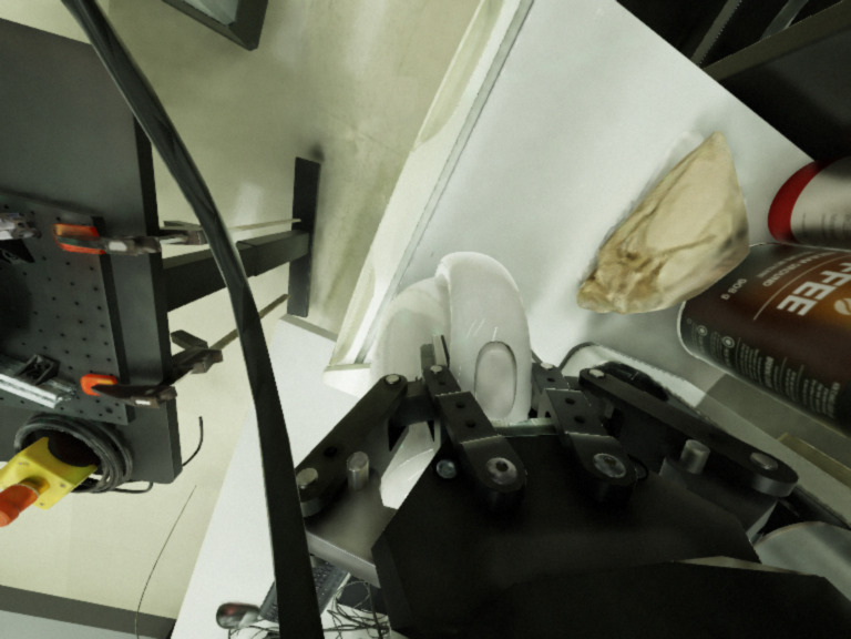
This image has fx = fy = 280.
[INFO] required lateral move for the brown paper bag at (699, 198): right
[INFO] Image up/down needed from the gripper's centerline for the brown paper bag: up
